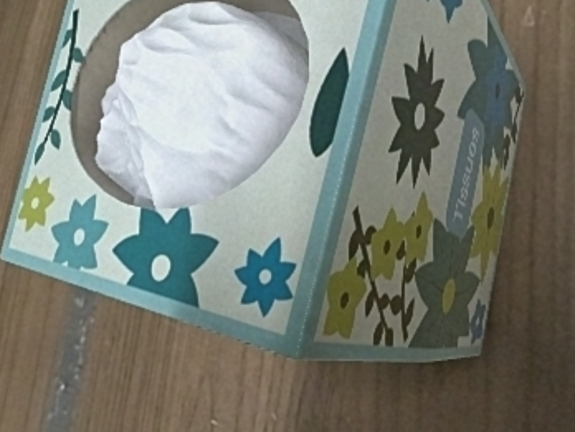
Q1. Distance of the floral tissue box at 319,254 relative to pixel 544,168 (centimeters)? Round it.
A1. ~14 centimeters

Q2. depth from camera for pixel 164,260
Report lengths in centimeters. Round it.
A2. ~16 centimeters

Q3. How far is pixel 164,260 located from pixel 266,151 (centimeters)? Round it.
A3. ~4 centimeters

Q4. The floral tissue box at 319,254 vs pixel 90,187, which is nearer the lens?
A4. The floral tissue box at 319,254

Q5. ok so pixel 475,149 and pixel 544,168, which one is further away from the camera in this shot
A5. Pixel 544,168

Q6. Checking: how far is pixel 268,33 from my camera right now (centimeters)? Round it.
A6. ~15 centimeters

